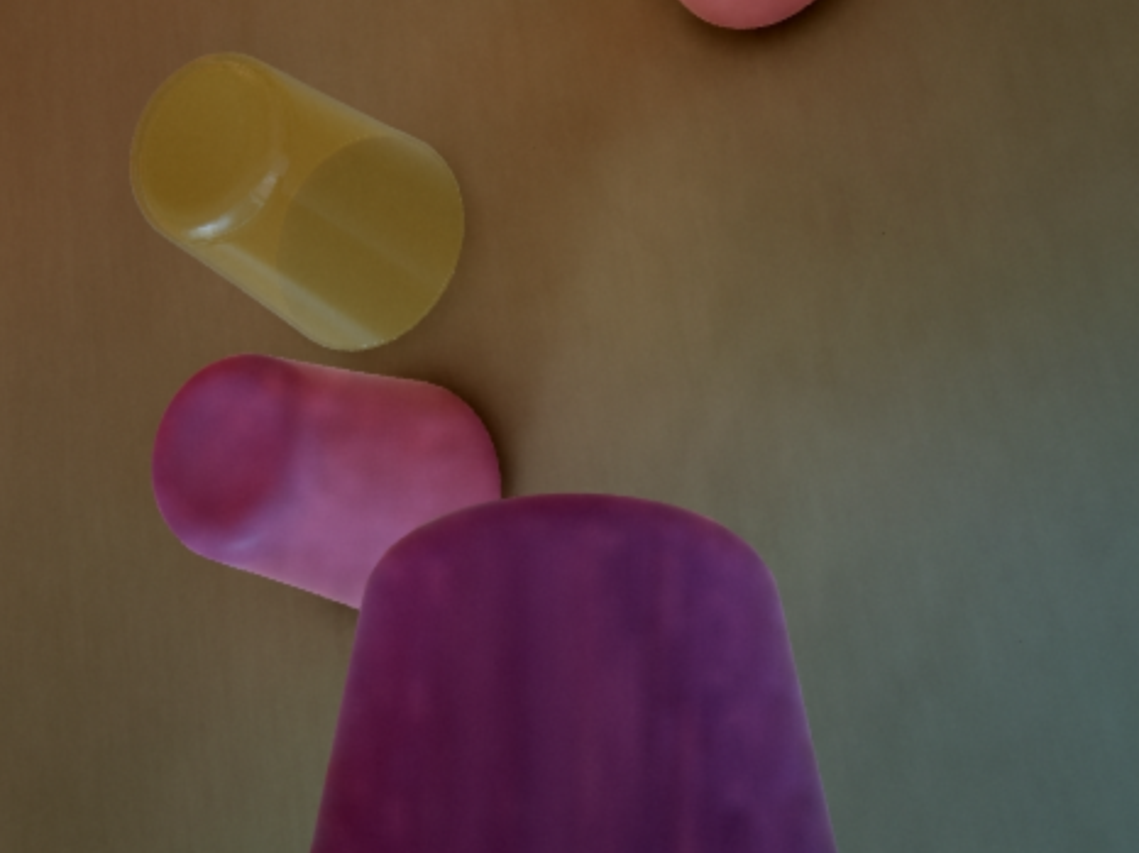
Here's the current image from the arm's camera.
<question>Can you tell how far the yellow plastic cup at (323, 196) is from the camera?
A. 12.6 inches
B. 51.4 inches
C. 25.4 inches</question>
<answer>A.</answer>
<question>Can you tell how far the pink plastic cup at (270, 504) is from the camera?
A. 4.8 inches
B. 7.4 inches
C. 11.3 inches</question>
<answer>C.</answer>
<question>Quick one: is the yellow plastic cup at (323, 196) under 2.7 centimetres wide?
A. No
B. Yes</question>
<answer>A.</answer>
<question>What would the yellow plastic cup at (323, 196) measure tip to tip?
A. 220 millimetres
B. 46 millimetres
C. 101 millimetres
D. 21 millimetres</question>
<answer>C.</answer>
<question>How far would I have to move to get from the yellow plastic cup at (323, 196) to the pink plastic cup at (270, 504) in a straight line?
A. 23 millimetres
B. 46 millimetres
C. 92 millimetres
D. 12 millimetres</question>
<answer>C.</answer>
